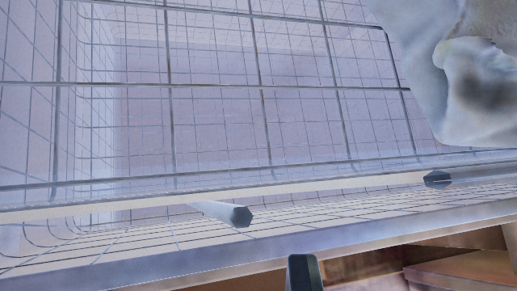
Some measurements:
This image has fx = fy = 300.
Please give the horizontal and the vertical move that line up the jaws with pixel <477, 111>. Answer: right 6.3 cm, up 5.7 cm
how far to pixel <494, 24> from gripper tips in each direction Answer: right 7.8 cm, up 8.3 cm, forward 4.8 cm
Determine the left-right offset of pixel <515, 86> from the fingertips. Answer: right 7.8 cm
